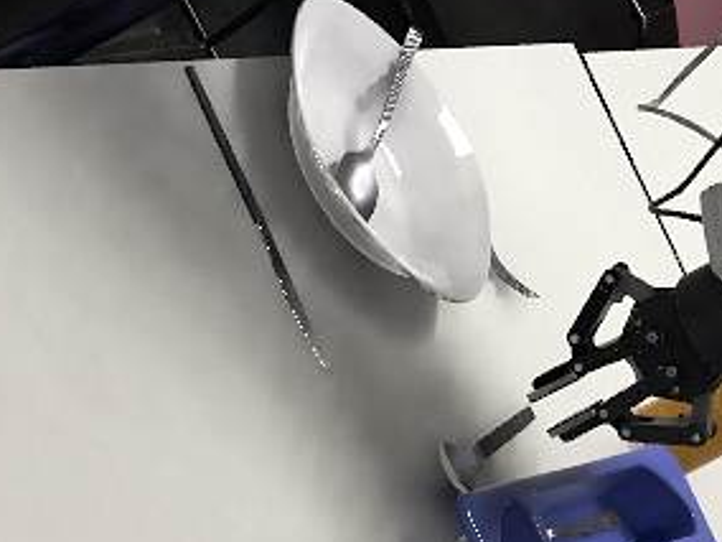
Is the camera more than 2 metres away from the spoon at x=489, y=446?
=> yes
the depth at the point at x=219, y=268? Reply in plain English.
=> The camera depth at the point at x=219, y=268 is 3.00 metres.
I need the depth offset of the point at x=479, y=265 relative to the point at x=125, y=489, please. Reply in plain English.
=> The front-to-back separation from the point at x=125, y=489 back to the point at x=479, y=265 is 0.44 metres.
